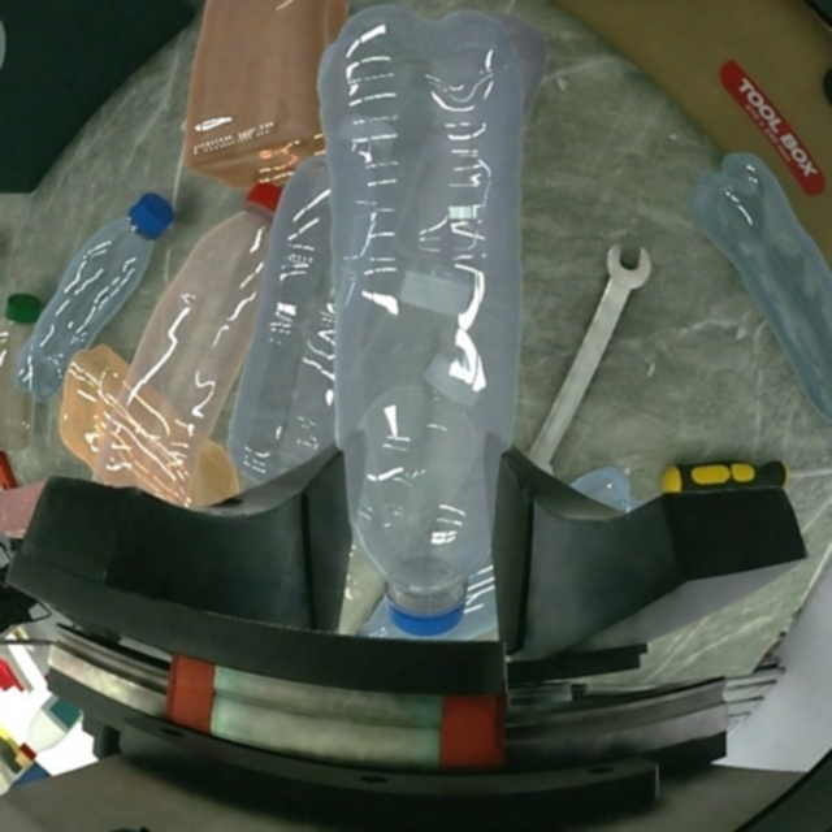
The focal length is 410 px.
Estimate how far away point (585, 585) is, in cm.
5.6
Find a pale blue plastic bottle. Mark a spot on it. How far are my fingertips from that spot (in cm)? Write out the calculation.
Where the fingertips would meet: pixel (426, 426), depth ≈ 14.5 cm
Pale blue plastic bottle: pixel (446, 215), depth ≈ 9.1 cm
Forward = object depth - fingertip depth = 9.1 - 14.5 = -5.4 cm
Right of the fingertips ≈ 0.4 cm
Down from the fingertips ≈ -5.2 cm
Distance = sqrt(forward^2 + right^2 + down^2) = sqrt((-5.4)^2 + 0.4^2 + (-5.2)^2) = 7.5 cm
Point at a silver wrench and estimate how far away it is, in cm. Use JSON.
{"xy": [549, 432], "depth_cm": 24.0}
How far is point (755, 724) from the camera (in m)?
0.289
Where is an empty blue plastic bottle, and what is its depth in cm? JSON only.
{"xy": [89, 273], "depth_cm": 20.6}
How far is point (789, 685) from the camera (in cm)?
26.6
